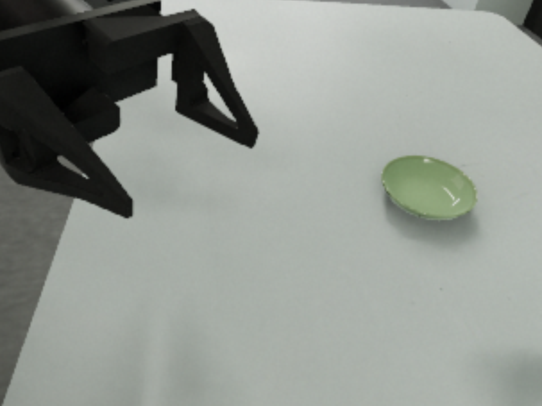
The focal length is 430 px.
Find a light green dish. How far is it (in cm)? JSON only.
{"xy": [428, 199], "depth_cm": 45.5}
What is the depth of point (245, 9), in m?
0.821
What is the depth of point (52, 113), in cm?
19.5
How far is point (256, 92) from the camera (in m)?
0.596
